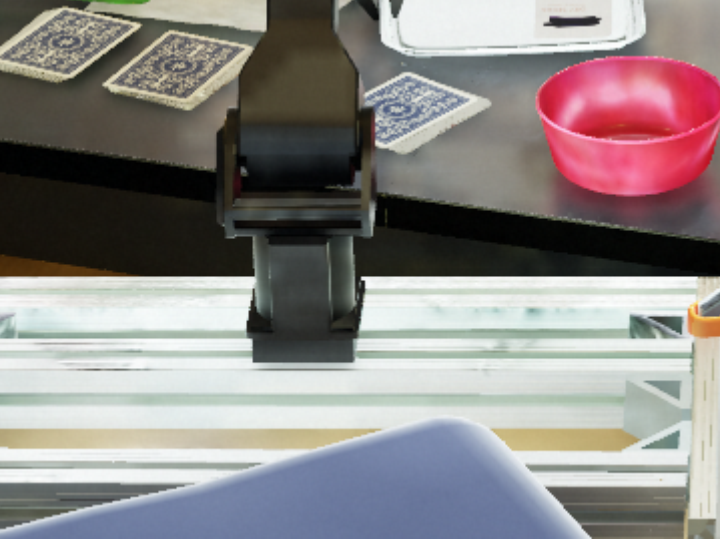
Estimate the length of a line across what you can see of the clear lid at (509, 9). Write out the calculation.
Physical span ≈ 17.3 cm
Endpoints: (381, 14), (643, 5)
Span in pixels = √((643 − 381)² + (14 − 5)²) = 262 px
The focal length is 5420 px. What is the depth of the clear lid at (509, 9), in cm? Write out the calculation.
Distance = focal length × physical span ÷ span in pixels = 5420 × 17.3 ÷ 262 = 357.9 cm
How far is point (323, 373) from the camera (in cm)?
310.7
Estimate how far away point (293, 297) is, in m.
3.085
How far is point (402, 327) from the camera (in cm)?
317.8
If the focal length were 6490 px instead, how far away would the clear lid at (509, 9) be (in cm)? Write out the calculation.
Distance = focal length × physical span ÷ span in pixels = 6490 × 17.3 ÷ 262 = 428.5 cm
